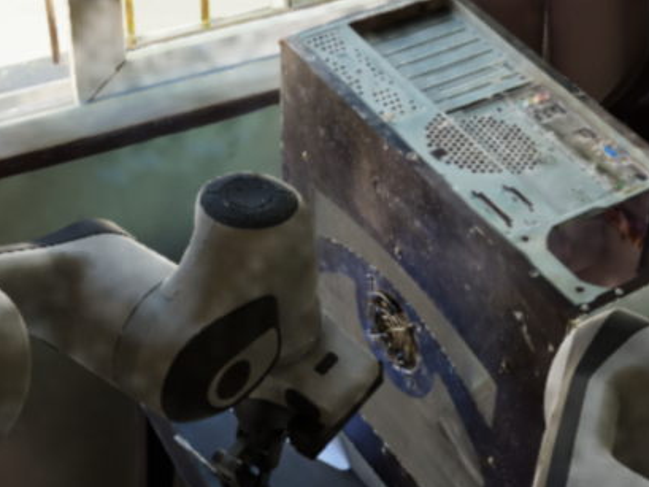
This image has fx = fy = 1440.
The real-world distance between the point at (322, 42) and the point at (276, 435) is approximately 0.36 m.
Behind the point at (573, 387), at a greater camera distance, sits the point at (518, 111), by 0.43 m.
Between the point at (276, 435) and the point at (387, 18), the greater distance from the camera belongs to the point at (387, 18).
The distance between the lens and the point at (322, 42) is 1.29 m.
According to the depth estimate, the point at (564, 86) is 1.24 m from the camera.
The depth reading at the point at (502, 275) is 1.09 m.
